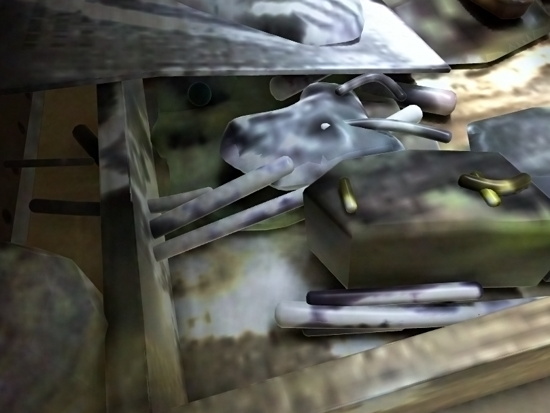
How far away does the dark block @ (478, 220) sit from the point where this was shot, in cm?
8.2
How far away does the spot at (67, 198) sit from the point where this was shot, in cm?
14.3
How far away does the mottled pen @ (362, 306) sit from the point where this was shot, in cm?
9.5
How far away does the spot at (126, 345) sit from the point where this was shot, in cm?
7.4
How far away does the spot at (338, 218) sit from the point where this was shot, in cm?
8.7
